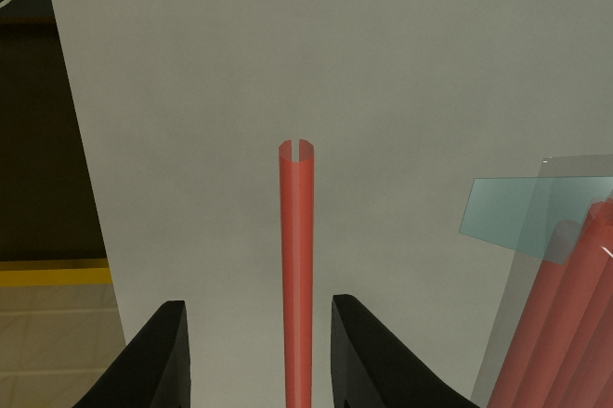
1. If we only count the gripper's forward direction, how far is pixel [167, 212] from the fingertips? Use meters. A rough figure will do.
Estimated 0.02 meters.
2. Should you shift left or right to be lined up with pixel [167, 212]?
Left, no doubt.
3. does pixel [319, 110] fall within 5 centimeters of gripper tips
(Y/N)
Y
